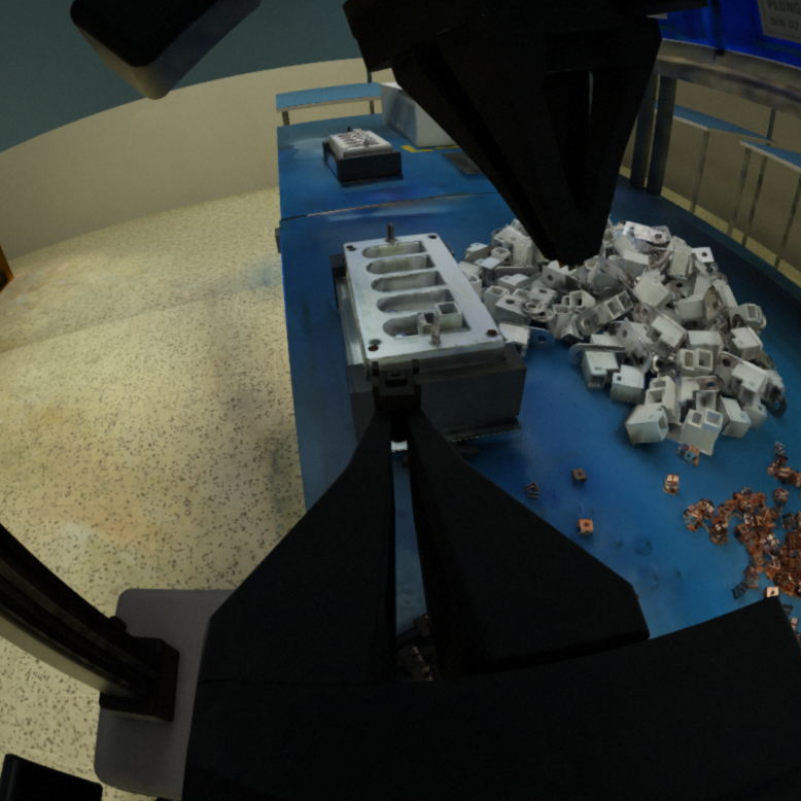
Determine whether the blue bin at (x=751, y=15) is positioned to the right of the gripper in the frame.
A) No
B) Yes
B) Yes
If the gripper moves 30 centimetres in the direction it points, is it still short of the blue bin at (x=751, y=15), or not?
A) Yes
B) No
B) No
